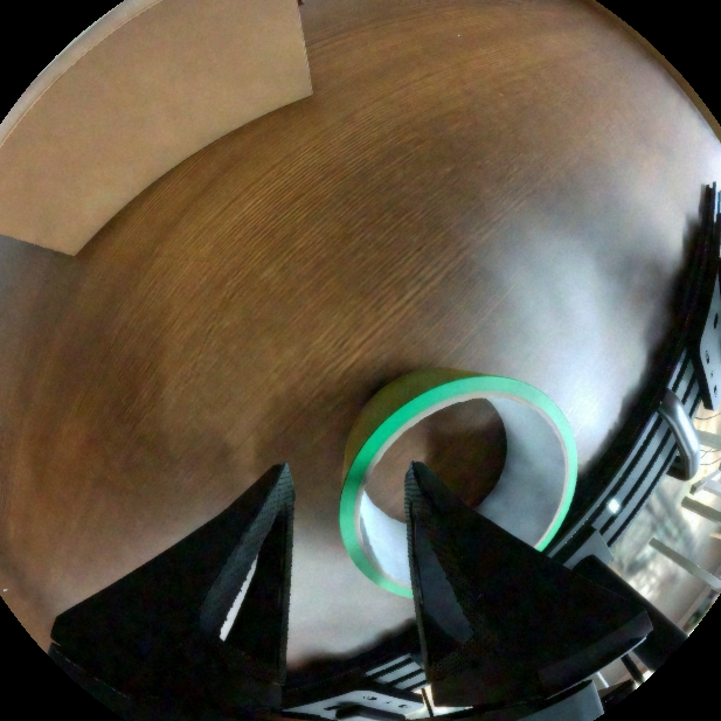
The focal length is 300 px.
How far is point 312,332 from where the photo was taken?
13.2 centimetres

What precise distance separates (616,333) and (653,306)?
2.17 inches

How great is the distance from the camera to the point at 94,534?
0.134 meters

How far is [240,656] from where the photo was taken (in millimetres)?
31

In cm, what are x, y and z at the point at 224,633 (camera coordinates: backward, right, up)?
(-13.8, -10.2, -20.5)

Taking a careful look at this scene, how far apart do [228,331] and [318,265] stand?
5.3cm

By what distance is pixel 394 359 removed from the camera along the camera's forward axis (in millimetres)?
133

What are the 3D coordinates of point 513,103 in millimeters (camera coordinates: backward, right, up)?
(-129, 105, 176)

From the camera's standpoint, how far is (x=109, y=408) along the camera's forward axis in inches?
5.18

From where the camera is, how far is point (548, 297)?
133 millimetres

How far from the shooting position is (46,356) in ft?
0.425

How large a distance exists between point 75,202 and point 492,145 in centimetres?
24.4

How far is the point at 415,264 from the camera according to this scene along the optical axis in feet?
0.432

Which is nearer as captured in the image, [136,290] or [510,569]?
[510,569]

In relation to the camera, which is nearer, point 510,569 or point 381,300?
point 510,569

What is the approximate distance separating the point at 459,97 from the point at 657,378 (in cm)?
22.6

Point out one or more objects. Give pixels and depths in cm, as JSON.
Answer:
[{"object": "green tape roll", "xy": [536, 444], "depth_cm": 10.4}]

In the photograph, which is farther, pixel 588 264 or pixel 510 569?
pixel 588 264
